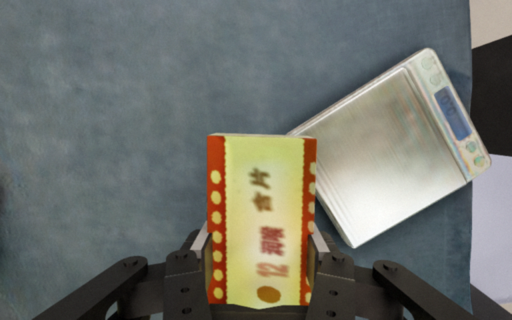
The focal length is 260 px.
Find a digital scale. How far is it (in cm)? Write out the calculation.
Location: (368, 187)
Edge pixels: (356, 90), (424, 208)
Span in the image = √((424 − 356)² + (208 − 90)²) = 136 px
Physical span ≈ 10.1 cm
Distance = focal length × physical span / span in the image = 260 × 10.1 / 136 = 19.3 cm
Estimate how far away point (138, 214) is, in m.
0.22
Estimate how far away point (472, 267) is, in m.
0.63
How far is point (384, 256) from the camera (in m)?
0.22
